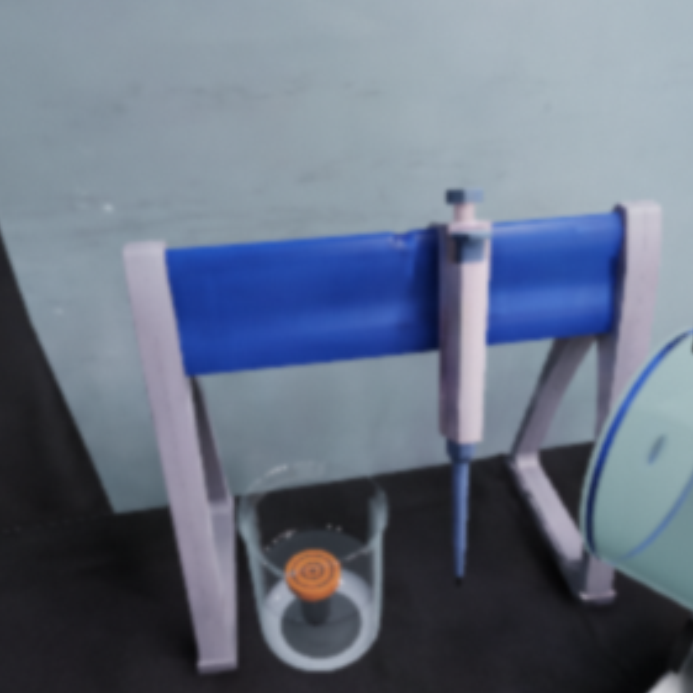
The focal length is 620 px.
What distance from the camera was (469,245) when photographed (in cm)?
32.3

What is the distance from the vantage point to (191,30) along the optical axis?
2.062 ft

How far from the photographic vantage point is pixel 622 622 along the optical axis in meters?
0.427

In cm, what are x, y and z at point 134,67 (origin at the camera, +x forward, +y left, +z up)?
(63.2, 20.6, 25.9)

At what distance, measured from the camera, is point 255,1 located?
0.629 meters

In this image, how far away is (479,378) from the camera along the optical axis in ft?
1.113

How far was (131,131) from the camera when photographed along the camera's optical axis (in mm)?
657

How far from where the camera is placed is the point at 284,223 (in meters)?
0.738

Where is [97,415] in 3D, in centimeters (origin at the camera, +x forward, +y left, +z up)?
(80.6, 33.2, -10.0)

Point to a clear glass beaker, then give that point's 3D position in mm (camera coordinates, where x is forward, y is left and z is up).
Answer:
[324, 546], at (424, 17, -147)

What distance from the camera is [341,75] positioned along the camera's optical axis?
67.7cm
